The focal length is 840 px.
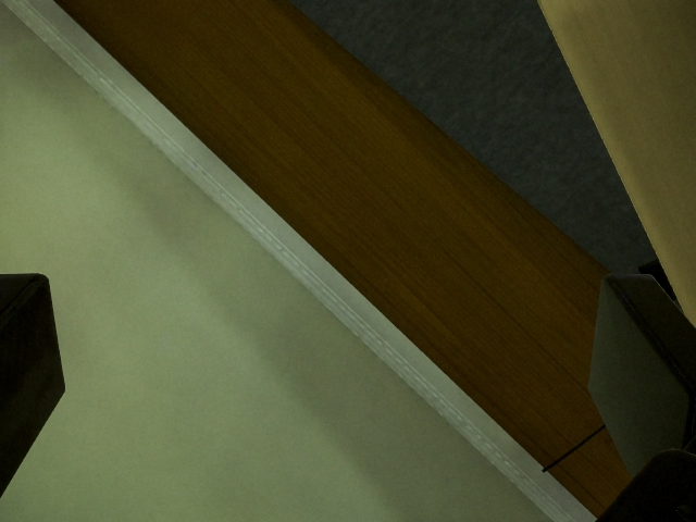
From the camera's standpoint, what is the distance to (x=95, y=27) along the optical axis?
1.520 meters

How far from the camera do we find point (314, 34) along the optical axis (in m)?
1.468

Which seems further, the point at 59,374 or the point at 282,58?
the point at 282,58

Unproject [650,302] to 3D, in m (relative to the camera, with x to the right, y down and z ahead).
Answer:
(0.042, 0.006, 0.117)

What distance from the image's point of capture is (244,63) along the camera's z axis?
1.504 m

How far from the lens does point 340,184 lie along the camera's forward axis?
155.8 centimetres

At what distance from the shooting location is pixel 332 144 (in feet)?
5.031

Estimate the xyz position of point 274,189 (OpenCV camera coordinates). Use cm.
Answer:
(-13.9, -13.5, 158.1)

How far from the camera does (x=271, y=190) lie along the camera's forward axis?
5.193 ft

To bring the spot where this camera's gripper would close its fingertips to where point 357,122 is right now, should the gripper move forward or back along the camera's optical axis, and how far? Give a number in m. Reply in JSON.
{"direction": "forward", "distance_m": 1.368}

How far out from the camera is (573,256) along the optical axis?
5.061ft

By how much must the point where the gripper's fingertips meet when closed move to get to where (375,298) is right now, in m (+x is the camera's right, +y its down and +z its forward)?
(0.058, 0.067, 1.486)

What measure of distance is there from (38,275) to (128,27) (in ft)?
4.887

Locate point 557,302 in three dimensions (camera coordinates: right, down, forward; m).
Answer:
(0.396, 0.079, 1.580)

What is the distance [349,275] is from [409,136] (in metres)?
0.298

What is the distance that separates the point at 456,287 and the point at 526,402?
283 mm

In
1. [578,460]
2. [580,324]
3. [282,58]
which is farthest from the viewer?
[578,460]

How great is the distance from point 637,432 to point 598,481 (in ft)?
5.626

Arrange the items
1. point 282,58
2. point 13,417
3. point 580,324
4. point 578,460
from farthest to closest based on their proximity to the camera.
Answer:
point 578,460 > point 580,324 > point 282,58 > point 13,417

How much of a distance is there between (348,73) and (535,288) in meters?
0.530

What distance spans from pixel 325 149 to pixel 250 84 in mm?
179

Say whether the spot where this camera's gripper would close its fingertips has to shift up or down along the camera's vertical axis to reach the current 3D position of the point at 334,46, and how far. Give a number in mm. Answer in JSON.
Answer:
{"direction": "up", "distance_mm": 384}

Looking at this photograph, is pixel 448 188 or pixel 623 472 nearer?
pixel 448 188

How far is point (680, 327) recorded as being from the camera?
0.359 ft

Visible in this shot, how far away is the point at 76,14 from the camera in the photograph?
4.976ft

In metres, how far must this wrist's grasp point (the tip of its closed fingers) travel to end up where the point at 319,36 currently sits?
1.384
